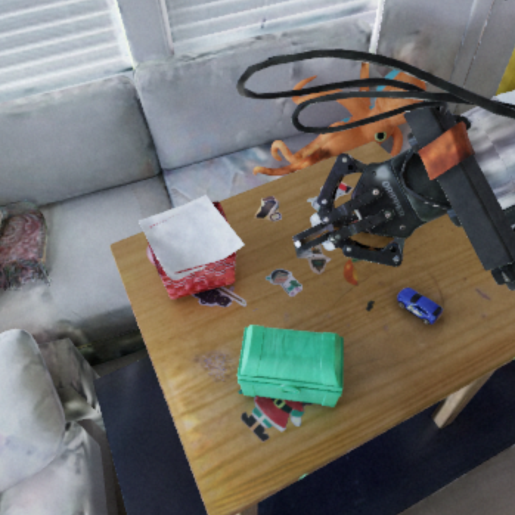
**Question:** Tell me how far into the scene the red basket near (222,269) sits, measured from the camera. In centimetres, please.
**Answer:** ~72.8cm

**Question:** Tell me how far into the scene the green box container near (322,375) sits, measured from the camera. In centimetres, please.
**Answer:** ~56.9cm

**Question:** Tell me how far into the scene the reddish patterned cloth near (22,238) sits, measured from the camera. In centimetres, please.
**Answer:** ~154.2cm

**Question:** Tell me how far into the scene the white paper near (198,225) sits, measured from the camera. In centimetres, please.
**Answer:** ~75.8cm

